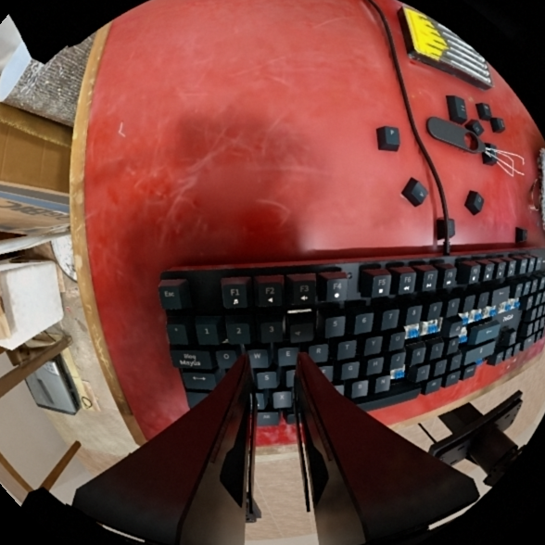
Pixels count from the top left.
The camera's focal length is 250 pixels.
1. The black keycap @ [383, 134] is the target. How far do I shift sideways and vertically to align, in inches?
It needs 3.4 in to the right and 4.1 in up.
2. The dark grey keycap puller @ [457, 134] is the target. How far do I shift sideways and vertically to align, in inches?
It needs 6.6 in to the right and 4.7 in up.
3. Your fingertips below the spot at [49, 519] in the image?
No.
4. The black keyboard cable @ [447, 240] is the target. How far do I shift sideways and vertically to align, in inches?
It needs 5.6 in to the right and 1.1 in up.
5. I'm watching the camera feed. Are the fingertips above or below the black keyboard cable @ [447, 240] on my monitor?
The fingertips appear below the black keyboard cable @ [447, 240] in the picture.
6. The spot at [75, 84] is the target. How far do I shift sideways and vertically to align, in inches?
It needs 11.3 in to the left and 9.2 in up.
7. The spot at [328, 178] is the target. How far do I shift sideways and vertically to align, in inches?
It needs 1.7 in to the right and 2.7 in up.
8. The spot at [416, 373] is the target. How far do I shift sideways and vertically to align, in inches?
It needs 4.6 in to the right and 2.8 in down.
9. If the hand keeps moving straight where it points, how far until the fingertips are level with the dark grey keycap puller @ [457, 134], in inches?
4.5 in.
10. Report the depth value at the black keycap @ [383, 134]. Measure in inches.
It's about 6.4 in away.
